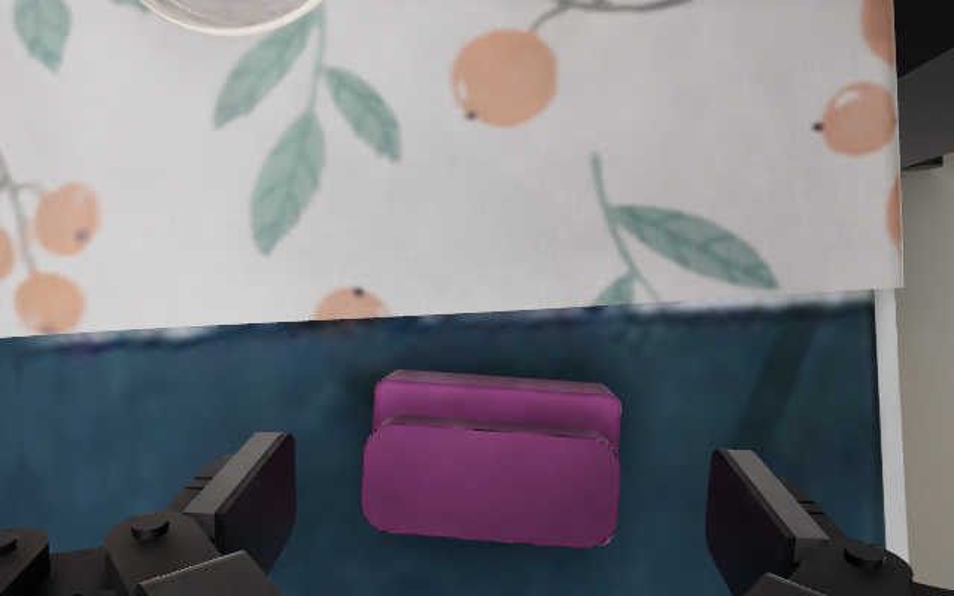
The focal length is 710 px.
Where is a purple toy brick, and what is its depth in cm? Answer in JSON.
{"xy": [452, 486], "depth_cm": 16.0}
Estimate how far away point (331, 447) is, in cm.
19.8
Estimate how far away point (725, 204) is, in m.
0.192
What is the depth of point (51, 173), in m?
0.201
